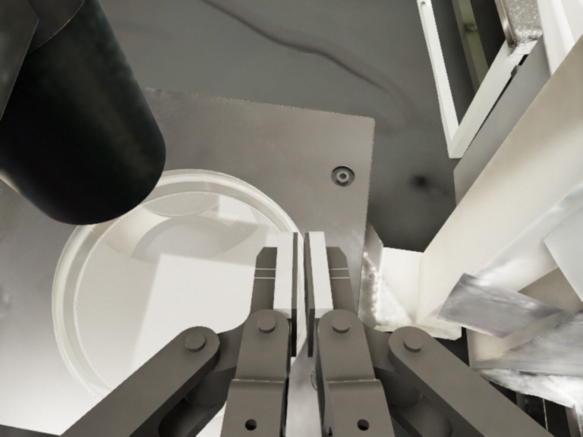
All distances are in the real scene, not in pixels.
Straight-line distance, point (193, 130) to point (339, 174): eight centimetres.
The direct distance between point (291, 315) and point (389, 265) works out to eleven centimetres.
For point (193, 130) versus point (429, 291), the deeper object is point (193, 130).
